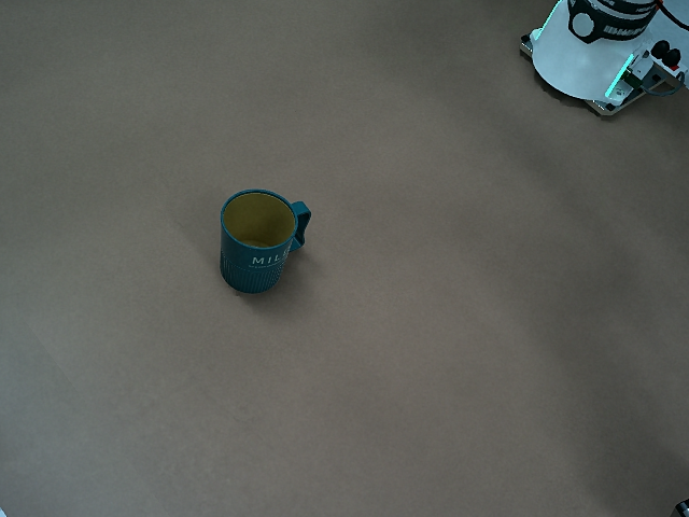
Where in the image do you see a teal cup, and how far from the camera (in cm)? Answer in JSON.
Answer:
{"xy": [269, 236], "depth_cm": 94.5}

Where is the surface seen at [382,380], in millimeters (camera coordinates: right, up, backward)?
(43, -137, -893)

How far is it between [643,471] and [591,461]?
0.061 metres

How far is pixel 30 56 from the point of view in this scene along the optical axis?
3.552 ft

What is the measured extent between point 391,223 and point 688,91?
64.7cm

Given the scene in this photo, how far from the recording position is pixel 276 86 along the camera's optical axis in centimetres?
114.4

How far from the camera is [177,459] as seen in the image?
79.4 cm

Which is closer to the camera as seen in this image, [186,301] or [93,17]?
[186,301]

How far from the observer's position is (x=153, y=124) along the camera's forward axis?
3.457ft

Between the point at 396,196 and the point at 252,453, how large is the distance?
0.412 m

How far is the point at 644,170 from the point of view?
119.6 cm

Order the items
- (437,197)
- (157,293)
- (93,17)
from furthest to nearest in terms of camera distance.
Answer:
1. (93,17)
2. (437,197)
3. (157,293)

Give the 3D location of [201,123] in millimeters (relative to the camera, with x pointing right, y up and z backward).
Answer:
(-192, 182, -1072)

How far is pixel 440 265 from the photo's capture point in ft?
3.310

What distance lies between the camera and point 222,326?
2.931 feet

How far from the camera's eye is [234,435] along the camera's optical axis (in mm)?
820

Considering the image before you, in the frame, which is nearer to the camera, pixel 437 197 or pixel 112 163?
pixel 112 163

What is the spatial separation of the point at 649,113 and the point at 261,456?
0.861 metres
